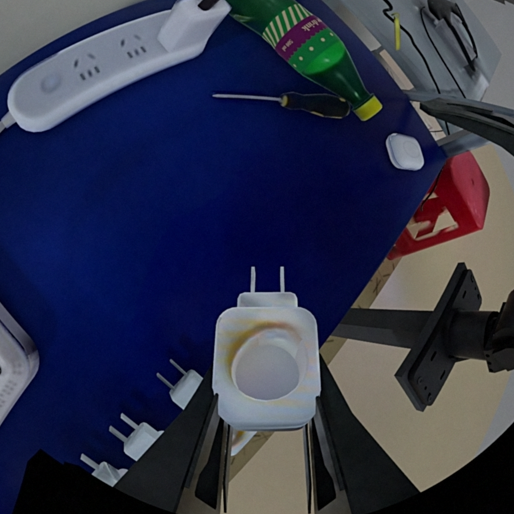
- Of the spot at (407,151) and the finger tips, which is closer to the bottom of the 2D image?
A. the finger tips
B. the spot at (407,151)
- A.
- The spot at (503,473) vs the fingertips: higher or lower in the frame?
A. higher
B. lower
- B.
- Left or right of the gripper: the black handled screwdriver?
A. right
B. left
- A.
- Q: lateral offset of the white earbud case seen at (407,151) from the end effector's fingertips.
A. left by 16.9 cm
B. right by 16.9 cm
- B.
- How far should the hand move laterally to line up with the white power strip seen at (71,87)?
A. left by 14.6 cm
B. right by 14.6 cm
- A.
